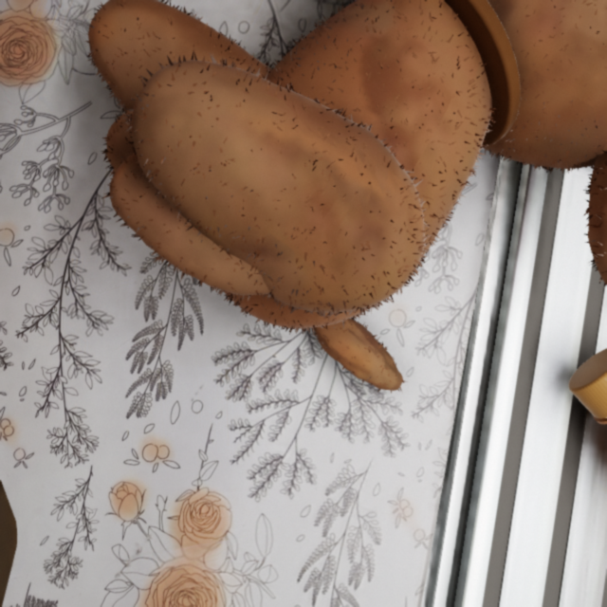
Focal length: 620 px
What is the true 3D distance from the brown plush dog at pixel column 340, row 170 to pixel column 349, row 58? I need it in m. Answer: It comes to 0.061 metres.
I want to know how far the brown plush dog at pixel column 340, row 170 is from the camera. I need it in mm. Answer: 191 millimetres.
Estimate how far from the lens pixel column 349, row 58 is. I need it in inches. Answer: 9.0 inches, roughly.
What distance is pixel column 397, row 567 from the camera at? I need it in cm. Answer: Approximately 31.2 centimetres.
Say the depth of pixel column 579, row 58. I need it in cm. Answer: Estimated at 22.8 centimetres.
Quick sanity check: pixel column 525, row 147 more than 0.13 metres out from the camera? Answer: Yes
